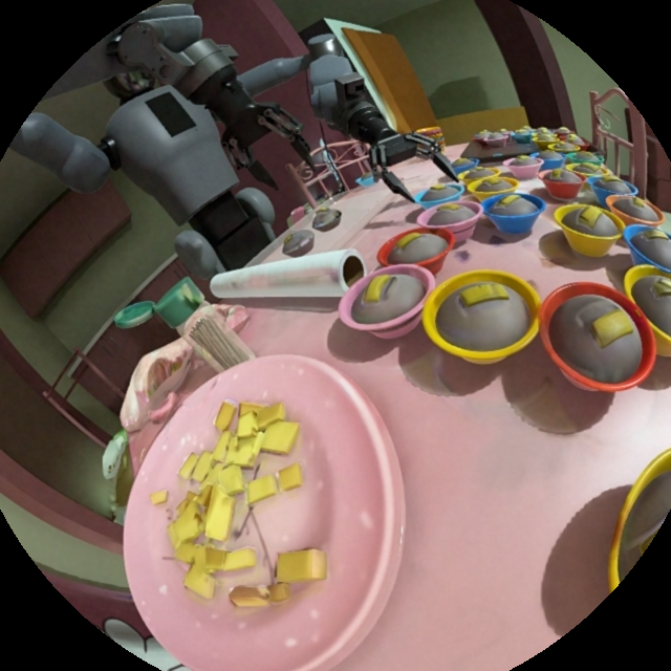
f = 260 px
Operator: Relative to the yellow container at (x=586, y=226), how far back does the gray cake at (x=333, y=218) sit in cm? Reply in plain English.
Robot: 30.5 cm, approximately.
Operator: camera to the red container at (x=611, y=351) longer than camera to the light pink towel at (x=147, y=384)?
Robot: no
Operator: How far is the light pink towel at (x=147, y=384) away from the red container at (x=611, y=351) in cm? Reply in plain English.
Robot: My estimate is 42.7 cm.
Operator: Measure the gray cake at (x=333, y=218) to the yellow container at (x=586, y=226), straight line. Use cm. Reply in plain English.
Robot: I'd say 39.0 cm.
